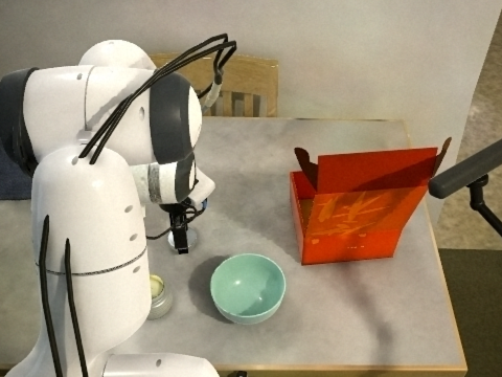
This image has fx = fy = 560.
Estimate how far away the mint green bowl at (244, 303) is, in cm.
112.0
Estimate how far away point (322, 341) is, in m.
1.120
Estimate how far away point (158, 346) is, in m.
1.102
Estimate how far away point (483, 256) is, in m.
2.229
